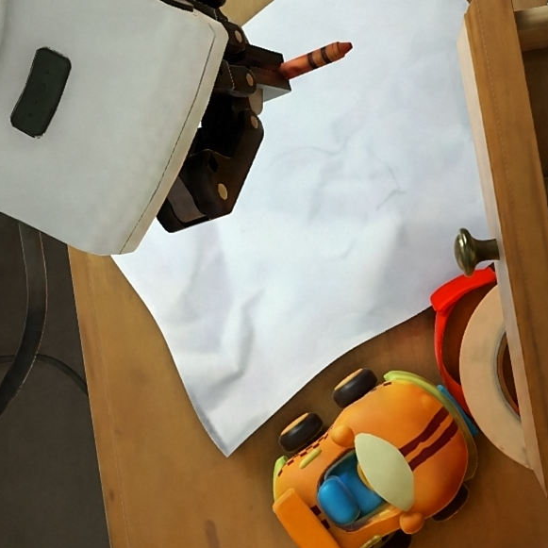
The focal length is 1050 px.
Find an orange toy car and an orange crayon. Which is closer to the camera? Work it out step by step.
Orange toy car: pixel (413, 441), depth ≈ 58.8 cm
Orange crayon: pixel (297, 65), depth ≈ 44.6 cm
Compare the depths: 44.6 < 58.8
Answer: orange crayon
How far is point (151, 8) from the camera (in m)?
0.241
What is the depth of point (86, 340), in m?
0.680
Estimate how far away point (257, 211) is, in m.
0.661
